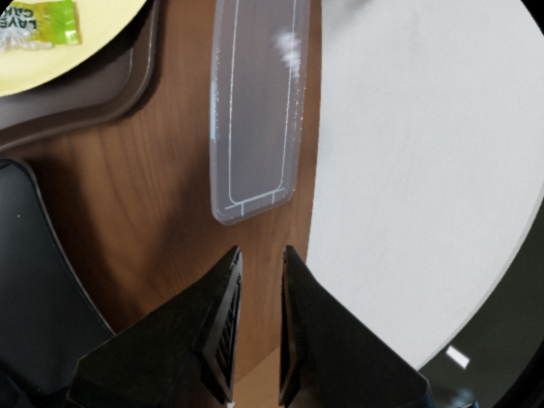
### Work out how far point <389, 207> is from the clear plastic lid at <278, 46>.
Looks like 26.9 cm.

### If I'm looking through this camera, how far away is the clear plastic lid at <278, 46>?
It's roughly 23.0 cm from the lens.

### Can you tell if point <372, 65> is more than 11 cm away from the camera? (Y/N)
Y.

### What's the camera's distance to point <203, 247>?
Point <203, 247> sits about 25.7 cm away.

